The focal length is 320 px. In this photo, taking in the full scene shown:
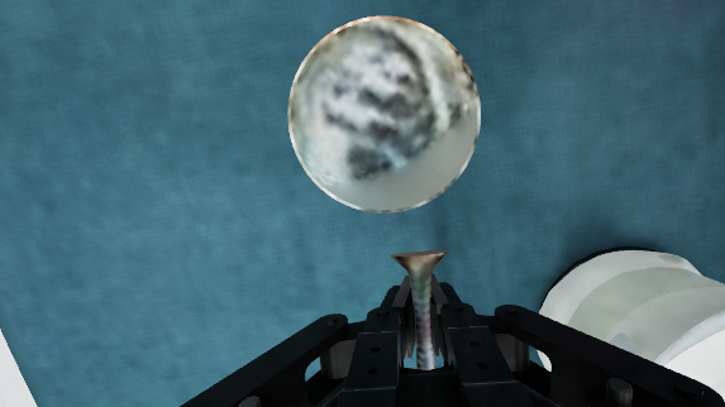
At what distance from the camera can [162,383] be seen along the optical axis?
296mm

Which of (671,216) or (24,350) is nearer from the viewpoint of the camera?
(671,216)

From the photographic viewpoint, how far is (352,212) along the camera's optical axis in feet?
0.81

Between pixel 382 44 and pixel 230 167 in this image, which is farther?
pixel 230 167

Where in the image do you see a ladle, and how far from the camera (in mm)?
(392, 77), 140 mm

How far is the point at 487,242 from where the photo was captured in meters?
0.24

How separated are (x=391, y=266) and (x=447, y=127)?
0.14 m

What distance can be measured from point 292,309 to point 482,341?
0.699ft

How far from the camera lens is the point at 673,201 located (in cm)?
21.1

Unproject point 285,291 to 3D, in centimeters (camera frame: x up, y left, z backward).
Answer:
(-7.3, 6.0, -26.6)

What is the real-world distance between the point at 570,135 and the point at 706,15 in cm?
11.4

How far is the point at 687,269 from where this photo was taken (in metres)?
0.19

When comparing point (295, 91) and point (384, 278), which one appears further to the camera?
point (384, 278)

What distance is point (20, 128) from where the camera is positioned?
0.28m

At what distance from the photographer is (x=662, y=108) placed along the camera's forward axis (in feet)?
0.67

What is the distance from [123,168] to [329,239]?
0.542ft

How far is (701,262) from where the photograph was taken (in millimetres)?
213

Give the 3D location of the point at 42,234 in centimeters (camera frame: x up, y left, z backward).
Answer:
(-2.7, 25.1, -28.8)
